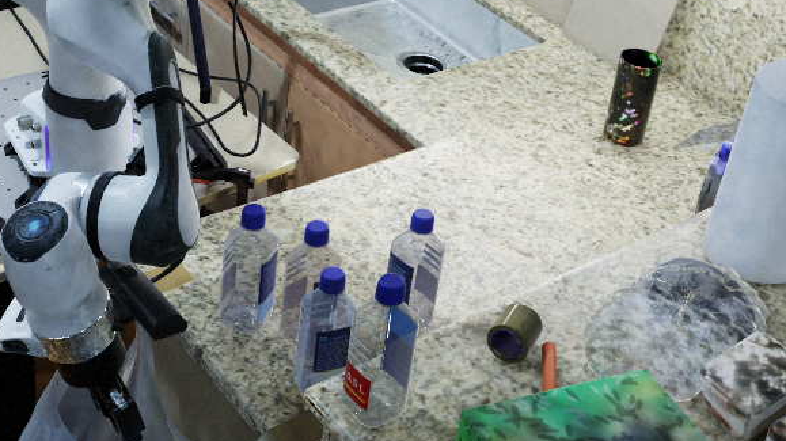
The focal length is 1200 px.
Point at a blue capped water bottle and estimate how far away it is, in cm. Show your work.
Location: (251, 296)
Opposite edges: (221, 276), (275, 281)
Size in pixels = sqrt((275 - 221)**2 + (281 - 276)**2) = 54 px
Real size ~ 7.0 cm
Depth = focal length * real size / size in pixels = 1200 * 7.0 / 54 = 155.6 cm
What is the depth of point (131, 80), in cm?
133.0
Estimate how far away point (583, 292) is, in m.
1.589
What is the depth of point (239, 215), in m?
1.800
